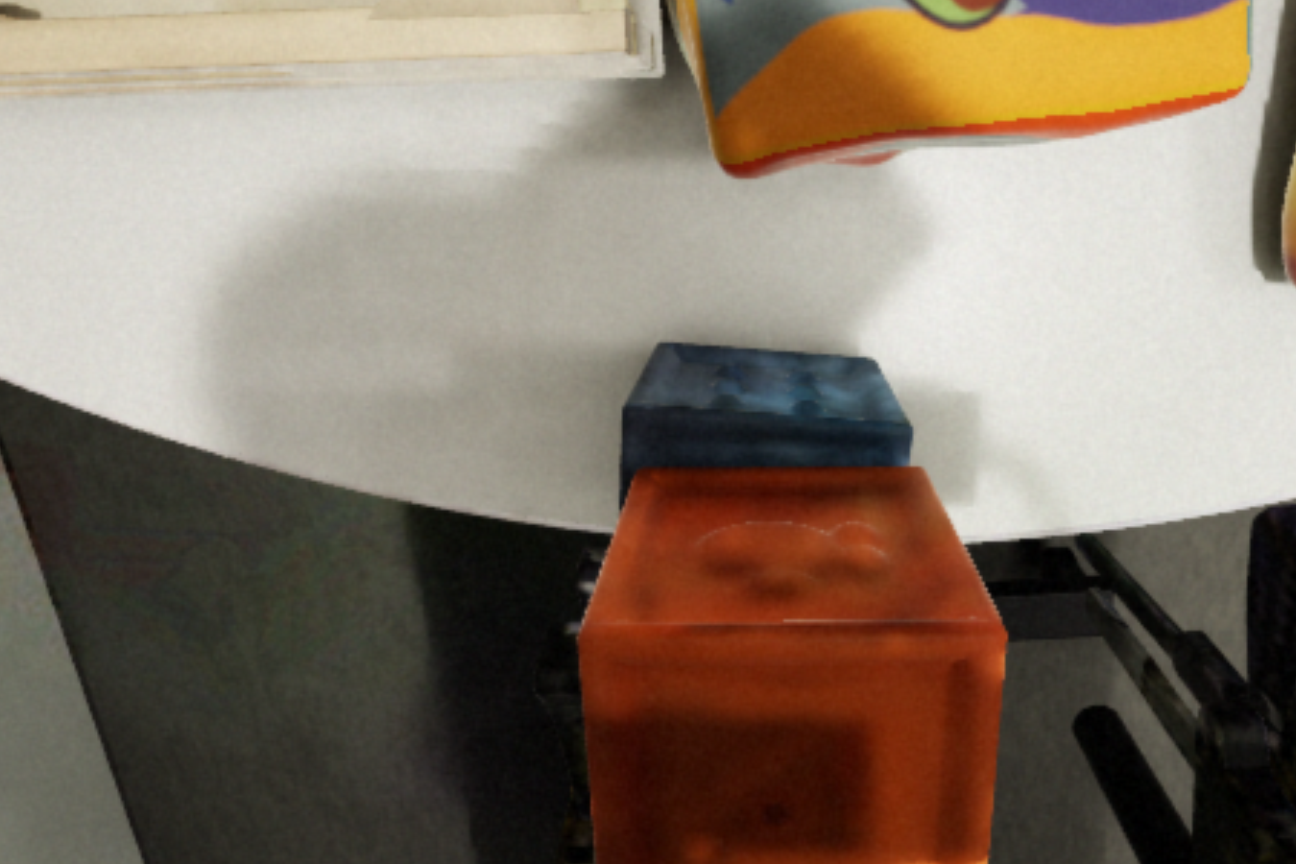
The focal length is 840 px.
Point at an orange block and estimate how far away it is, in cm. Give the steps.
Location: (856, 721)
Edge pixels: (584, 714), (998, 714)
Size in the image = 998 - 584 = 414 px
Real size ~ 5.3 cm
Distance from the camera = focal length * real size / size in the image = 840 * 5.3 / 414 = 10.8 cm
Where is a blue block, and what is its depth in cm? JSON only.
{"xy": [724, 419], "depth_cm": 15.4}
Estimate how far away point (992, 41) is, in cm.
11.3
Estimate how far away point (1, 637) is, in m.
0.98
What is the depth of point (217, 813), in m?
1.15
